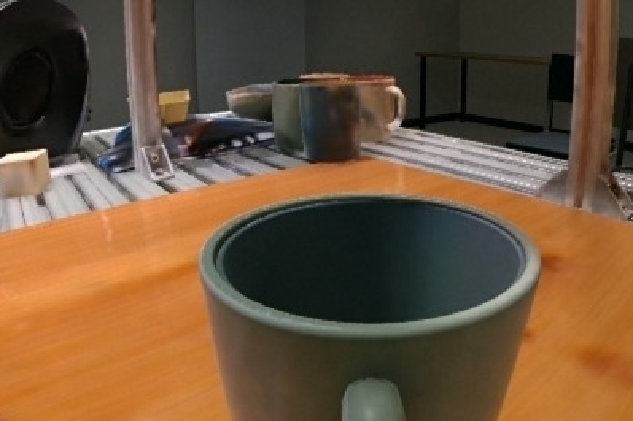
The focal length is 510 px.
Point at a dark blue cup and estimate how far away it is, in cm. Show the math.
Position in the image: (333, 139)
Opposite edges: (300, 121), (361, 121)
Size in pixels = 361 - 300 = 61 px
Actual size: about 7.1 cm
Depth = focal length * actual size / size in pixels = 510 * 7.1 / 61 = 59.4 cm
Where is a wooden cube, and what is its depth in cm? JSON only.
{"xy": [18, 181], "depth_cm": 46.4}
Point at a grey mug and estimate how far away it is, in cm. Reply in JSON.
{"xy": [430, 302], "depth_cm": 15.9}
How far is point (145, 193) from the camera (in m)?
0.489
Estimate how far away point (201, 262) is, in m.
0.109
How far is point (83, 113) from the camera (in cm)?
60.6
